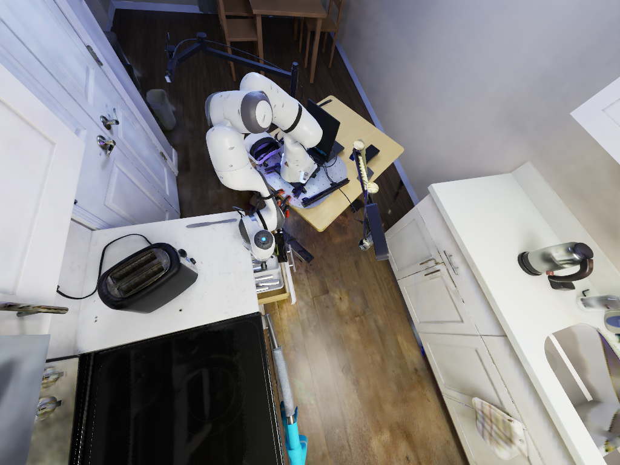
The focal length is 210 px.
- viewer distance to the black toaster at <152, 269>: 28.0 inches.
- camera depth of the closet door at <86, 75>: 42.1 inches.
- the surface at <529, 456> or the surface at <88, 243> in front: The surface at <88, 243>.
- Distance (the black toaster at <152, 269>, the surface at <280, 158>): 34.1 inches.
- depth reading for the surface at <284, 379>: 33.0 inches.
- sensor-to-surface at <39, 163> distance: 16.4 inches.
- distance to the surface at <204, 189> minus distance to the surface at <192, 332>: 50.3 inches.
